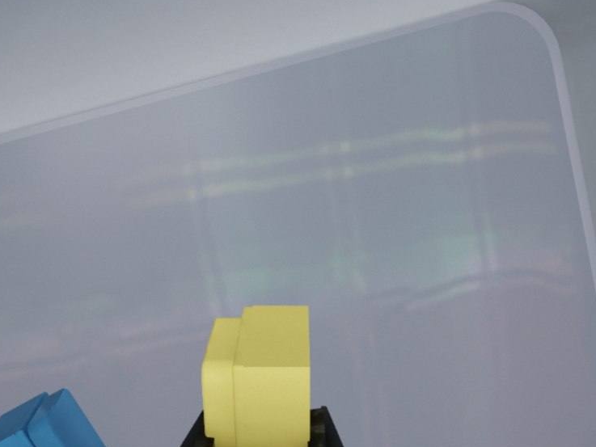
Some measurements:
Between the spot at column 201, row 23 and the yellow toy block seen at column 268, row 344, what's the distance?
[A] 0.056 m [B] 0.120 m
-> A
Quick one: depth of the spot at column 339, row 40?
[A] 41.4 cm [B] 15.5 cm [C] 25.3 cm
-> B
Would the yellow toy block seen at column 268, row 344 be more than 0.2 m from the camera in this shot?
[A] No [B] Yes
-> A
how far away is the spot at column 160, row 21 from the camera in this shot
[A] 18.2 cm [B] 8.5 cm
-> B
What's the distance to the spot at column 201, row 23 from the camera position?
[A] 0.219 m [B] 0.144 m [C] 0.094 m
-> C
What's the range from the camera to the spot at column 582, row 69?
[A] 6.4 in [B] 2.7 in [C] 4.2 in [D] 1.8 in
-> A
